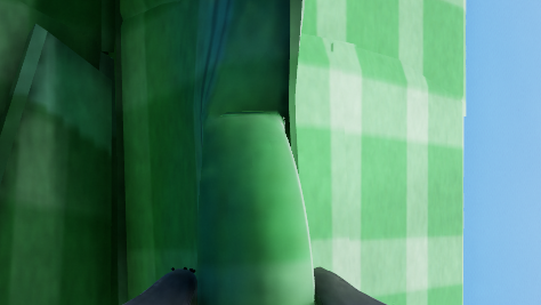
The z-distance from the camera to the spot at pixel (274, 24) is 139 mm.
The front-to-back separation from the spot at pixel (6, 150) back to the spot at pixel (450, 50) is 137 mm.
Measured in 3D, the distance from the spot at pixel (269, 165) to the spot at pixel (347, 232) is 130 mm.
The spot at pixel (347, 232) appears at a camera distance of 250 mm.
